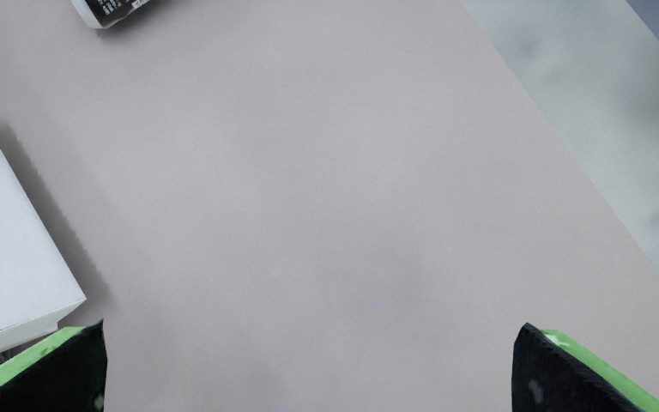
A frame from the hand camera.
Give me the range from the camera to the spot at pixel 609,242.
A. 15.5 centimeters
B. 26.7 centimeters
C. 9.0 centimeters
B.
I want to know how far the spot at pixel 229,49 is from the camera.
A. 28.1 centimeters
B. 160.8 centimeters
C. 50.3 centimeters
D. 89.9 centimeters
A.
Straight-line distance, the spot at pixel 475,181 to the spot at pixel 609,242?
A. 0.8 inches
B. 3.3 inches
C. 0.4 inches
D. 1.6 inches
B.
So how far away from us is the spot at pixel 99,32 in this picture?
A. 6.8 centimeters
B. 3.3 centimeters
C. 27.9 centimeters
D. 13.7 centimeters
C.
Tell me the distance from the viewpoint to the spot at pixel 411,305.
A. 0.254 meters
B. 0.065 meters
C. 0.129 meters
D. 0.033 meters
A.
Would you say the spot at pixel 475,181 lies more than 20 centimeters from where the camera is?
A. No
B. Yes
B.
